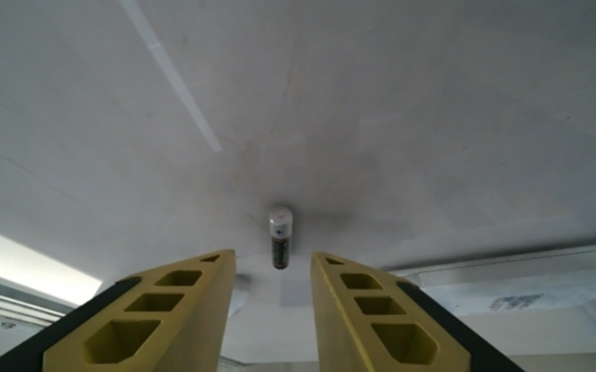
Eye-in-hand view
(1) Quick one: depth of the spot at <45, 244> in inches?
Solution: Depth: 4.5 inches.
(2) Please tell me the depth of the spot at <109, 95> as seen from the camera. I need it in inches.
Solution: 2.3 inches, roughly.
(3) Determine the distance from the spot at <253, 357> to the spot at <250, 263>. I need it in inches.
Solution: It's about 15.4 inches.
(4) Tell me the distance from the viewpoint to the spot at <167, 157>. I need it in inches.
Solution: Approximately 2.9 inches.
